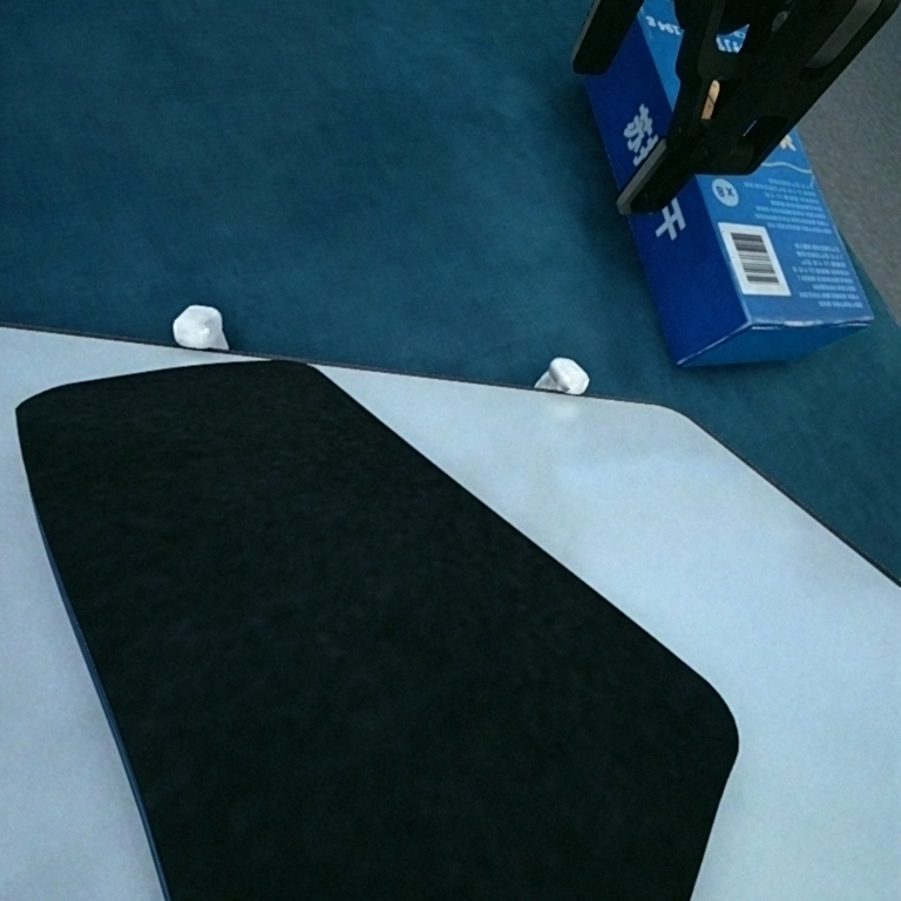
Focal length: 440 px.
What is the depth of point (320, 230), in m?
0.207
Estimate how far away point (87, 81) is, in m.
0.192
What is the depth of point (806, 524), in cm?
13.6
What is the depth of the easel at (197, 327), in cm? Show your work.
Real span ≈ 1.6 cm
Edges: (173, 326), (221, 328)
Span in pixels = sqrt((221 - 173)^2 + (328 - 326)^2) = 48 px
Depth = focal length * real span / span in pixels = 440 * 1.6 / 48 = 14.7 cm
